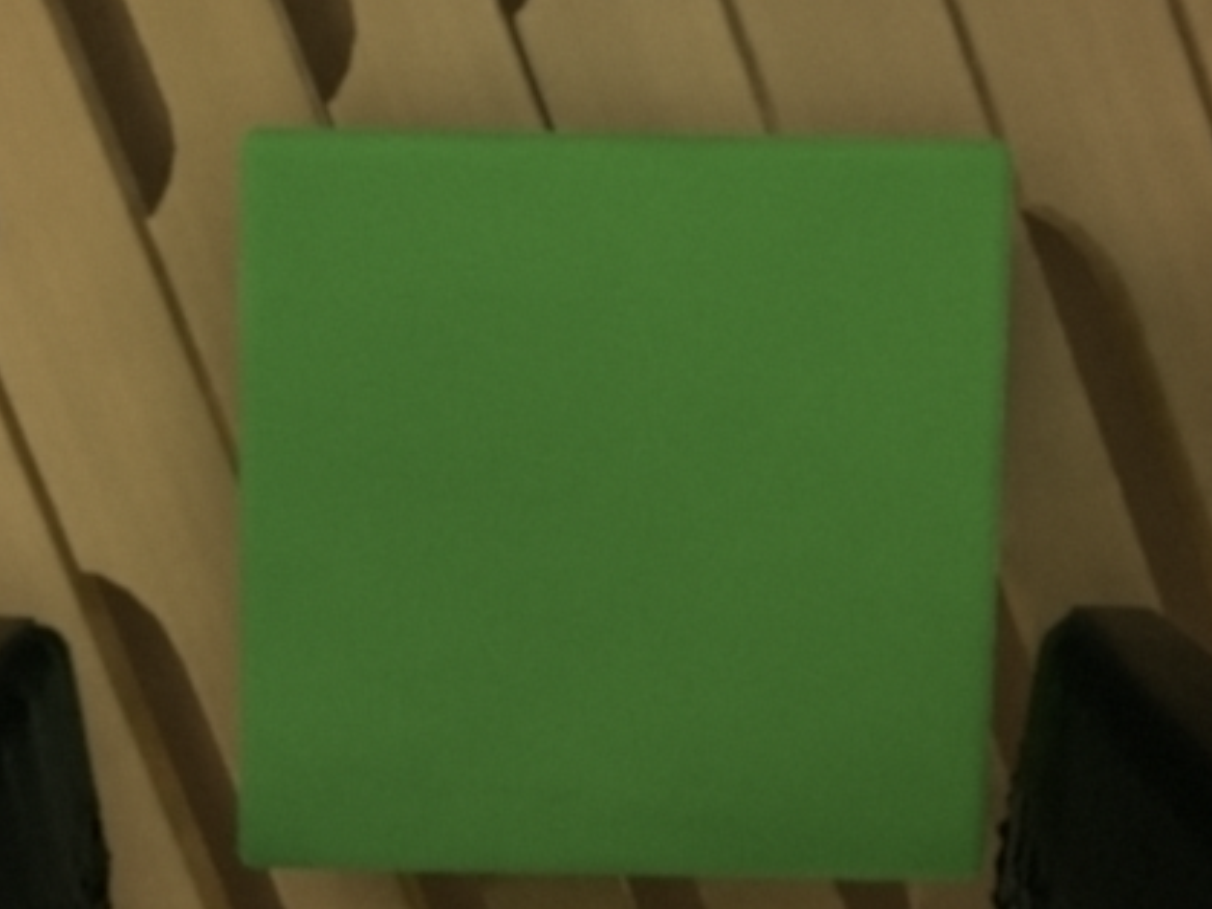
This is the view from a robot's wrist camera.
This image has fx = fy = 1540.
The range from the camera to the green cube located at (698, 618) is 6.7 cm.
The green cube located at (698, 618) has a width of 3.3 cm.
